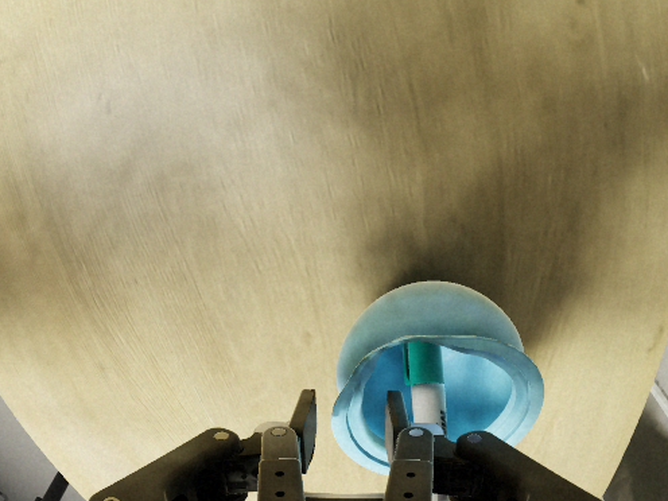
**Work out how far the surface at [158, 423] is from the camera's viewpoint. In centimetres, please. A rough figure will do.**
~30 centimetres

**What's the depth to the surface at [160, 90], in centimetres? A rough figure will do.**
~19 centimetres

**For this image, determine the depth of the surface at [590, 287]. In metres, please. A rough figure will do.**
~0.22 metres

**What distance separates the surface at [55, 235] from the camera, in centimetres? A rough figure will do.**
~23 centimetres

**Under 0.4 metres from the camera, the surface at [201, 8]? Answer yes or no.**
yes

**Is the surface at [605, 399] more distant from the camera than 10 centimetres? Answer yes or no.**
yes

